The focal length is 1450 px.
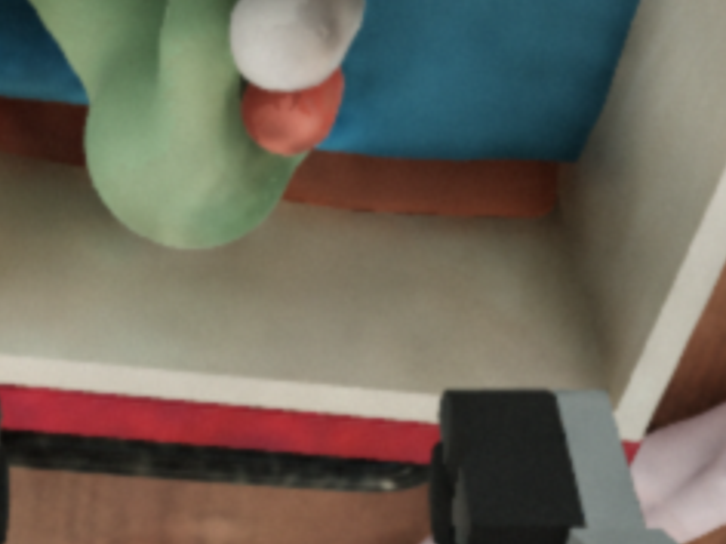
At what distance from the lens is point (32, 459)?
0.885 ft

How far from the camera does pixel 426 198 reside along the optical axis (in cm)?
22.9

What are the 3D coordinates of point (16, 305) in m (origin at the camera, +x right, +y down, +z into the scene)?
(-0.048, 0.005, 0.198)

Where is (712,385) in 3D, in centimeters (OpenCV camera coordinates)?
(7.7, 2.5, 32.9)

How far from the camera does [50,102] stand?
0.221 m

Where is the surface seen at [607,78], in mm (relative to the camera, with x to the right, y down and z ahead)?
(36, -29, 219)

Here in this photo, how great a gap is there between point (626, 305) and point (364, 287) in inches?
1.47

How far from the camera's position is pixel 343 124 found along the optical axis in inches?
8.59

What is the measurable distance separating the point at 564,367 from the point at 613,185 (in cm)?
2.8

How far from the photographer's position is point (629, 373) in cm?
20.3

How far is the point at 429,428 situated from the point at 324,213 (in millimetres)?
40

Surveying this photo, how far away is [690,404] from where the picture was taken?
0.333 meters

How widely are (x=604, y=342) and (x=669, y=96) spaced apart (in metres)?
0.037

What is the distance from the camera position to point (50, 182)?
21.9 cm

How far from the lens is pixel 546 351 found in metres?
0.213

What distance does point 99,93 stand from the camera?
0.553 feet
